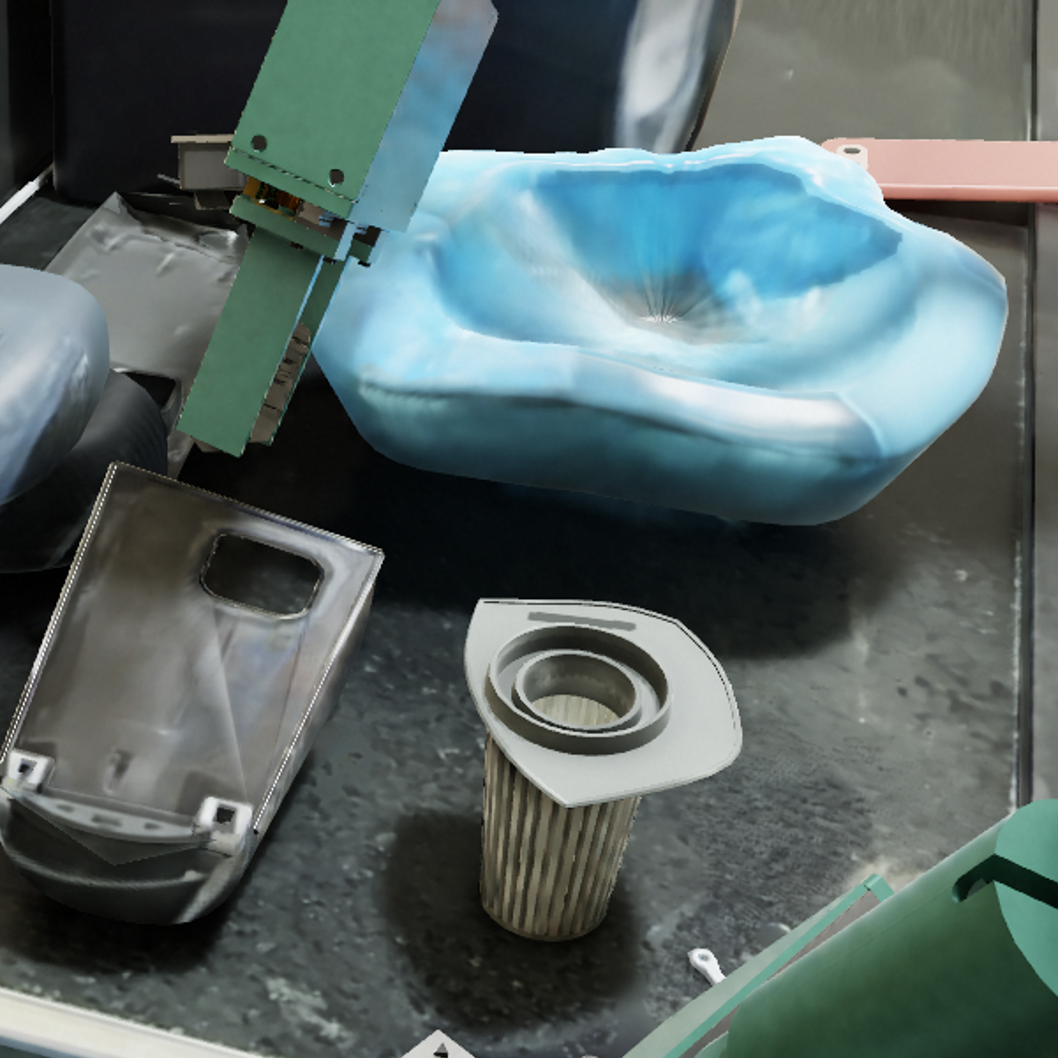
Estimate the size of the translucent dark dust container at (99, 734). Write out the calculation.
Actual span ≈ 15.8 cm
Edge pixels: (98, 914), (254, 508)
Span in pixels = sqrt((254 - 98)^2 + (914 - 508)^2) = 435 px
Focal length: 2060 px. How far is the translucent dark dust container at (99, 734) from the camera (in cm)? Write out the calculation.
Depth = focal length * actual span / span in pixels = 2060 * 15.8 / 435 = 74.8 cm
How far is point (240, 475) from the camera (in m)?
0.943
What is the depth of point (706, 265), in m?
0.948
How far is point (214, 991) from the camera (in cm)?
68.9
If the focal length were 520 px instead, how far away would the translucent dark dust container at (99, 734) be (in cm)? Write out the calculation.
Depth = focal length * actual span / span in pixels = 520 * 15.8 / 435 = 18.9 cm
